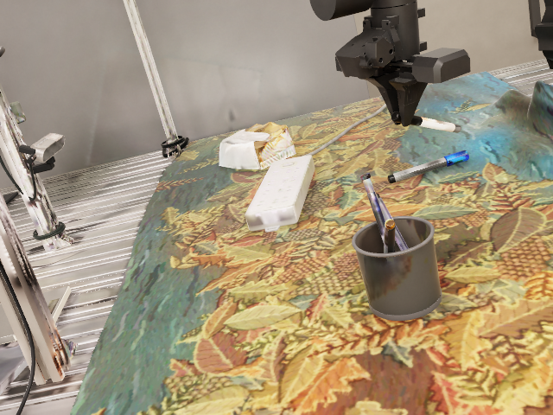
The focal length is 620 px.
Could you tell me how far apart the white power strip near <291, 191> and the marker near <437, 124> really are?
24.6cm
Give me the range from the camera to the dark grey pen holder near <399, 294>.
61.8cm
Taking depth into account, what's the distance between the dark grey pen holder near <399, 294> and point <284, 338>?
13.1cm
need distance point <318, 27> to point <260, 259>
79.0cm
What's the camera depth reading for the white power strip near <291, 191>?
96.6cm
